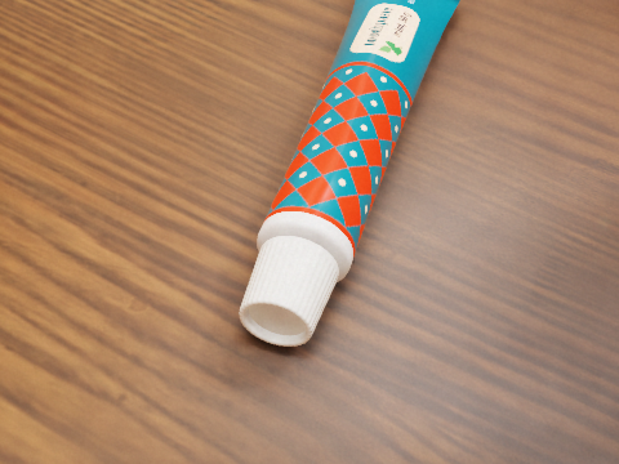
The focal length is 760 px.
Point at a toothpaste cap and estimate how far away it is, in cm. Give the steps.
Location: (277, 295)
Opposite edges: (271, 344), (307, 239)
Apparent span = sqrt((307 - 271)^2 + (344 - 239)^2) = 111 px
Physical span: about 2.3 cm
Distance = focal length * physical span / apparent span = 760 * 2.3 / 111 = 15.7 cm
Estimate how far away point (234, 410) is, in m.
0.154
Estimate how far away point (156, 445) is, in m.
0.147
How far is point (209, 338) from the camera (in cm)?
16.3
